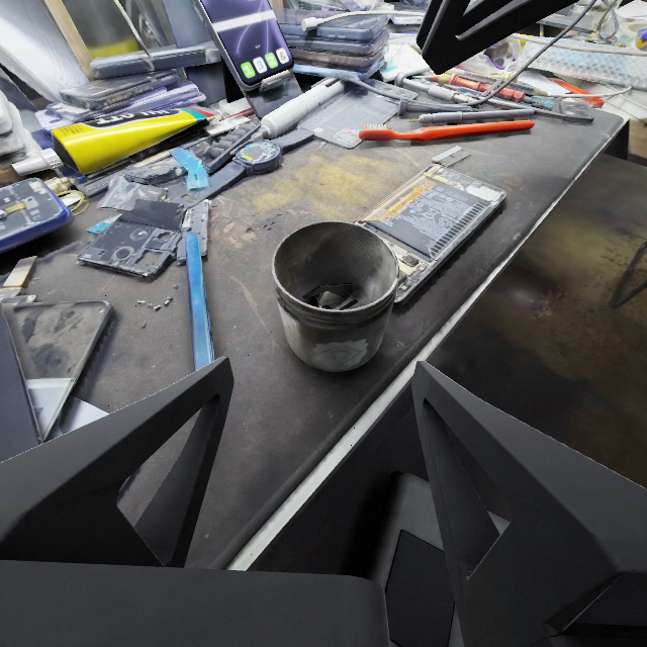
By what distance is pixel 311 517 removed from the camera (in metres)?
0.90

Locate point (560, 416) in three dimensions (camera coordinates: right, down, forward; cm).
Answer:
(86.9, 33.9, 105.4)

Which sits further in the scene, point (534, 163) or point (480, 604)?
point (534, 163)

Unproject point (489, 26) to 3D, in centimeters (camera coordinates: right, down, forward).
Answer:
(7.7, -13.7, 13.3)

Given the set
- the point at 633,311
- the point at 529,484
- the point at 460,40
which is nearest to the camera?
the point at 529,484

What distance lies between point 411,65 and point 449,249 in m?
0.35

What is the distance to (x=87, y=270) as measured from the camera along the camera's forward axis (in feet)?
0.69

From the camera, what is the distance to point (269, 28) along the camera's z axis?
0.972 feet

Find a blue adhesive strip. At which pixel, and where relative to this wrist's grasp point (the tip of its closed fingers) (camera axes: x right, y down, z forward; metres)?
[192,163], offset (-0.122, -0.170, 0.154)

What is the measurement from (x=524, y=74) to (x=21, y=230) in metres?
0.59

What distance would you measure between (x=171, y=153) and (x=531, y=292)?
1572mm

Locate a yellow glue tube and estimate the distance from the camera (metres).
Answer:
[112,144], 0.254 metres

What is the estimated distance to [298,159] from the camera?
0.948 ft

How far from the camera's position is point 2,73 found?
0.28 m

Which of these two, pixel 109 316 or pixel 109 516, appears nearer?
pixel 109 516

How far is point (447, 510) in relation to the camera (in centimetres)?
8.5

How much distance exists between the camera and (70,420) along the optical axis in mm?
147

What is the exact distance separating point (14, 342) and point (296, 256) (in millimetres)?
173

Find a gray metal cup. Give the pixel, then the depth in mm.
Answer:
(337,251), 160 mm

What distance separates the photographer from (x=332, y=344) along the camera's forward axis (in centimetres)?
13.2
